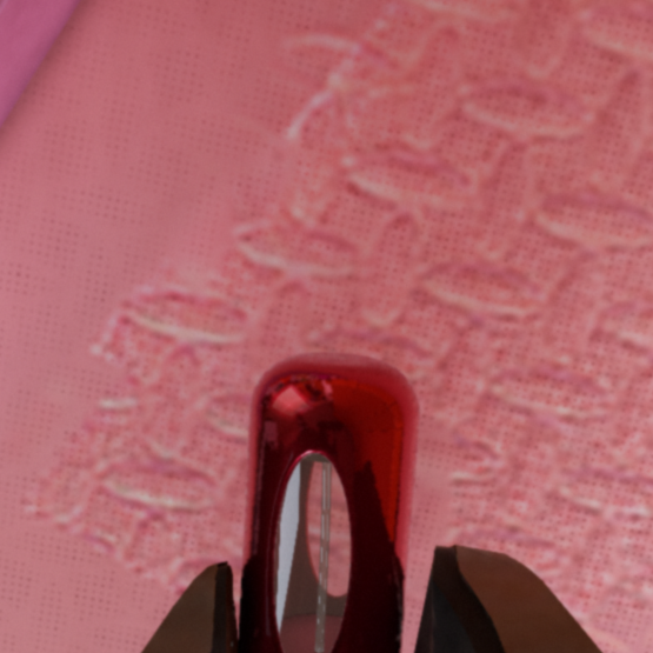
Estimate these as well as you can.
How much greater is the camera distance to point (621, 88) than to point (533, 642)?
Approx. 3.9 in

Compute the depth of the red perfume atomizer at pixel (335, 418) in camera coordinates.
Approx. 3.7 in

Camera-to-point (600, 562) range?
Approx. 7.3 in

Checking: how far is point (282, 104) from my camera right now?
Approx. 6.7 in

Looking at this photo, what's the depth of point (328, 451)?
Approx. 3.7 in

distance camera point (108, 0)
Approx. 6.5 in

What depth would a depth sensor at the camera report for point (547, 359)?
Approx. 7.0 in

